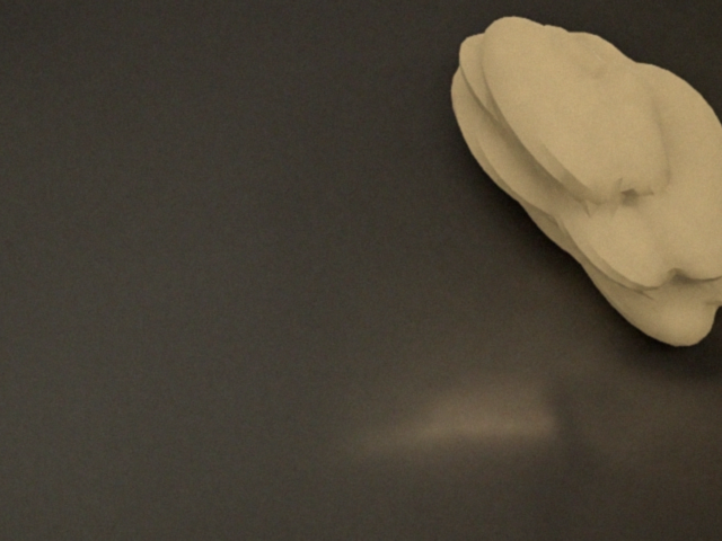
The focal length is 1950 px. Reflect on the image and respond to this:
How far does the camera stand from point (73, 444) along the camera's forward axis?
1.045ft

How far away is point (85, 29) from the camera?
385 millimetres

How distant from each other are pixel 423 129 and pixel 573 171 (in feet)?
0.164

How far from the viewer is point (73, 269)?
1.128ft

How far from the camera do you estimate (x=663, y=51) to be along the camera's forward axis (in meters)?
0.374

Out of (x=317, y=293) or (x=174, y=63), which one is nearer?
(x=317, y=293)

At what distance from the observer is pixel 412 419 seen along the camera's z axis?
0.319m

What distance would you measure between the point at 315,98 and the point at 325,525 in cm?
9.7

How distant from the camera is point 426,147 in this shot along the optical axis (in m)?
0.360

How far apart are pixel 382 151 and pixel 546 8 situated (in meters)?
0.050

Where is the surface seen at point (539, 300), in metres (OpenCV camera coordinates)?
(0.031, 0.005, 0.335)

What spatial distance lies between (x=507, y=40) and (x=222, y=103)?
61 mm

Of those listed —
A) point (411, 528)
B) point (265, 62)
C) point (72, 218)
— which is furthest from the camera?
point (265, 62)

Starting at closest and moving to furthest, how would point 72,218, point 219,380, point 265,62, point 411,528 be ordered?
point 411,528 → point 219,380 → point 72,218 → point 265,62

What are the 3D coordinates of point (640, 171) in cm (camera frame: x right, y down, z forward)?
(4.6, -1.6, 32.0)

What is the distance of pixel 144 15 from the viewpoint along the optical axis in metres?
0.387

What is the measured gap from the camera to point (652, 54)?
374 mm

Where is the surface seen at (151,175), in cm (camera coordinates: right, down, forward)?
(-3.8, -1.8, 35.8)

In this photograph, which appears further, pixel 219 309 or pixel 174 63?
pixel 174 63

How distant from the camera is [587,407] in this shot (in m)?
0.319

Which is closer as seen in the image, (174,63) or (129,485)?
(129,485)

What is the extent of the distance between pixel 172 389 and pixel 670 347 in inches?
3.29

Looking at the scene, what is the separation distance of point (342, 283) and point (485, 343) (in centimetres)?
2.8
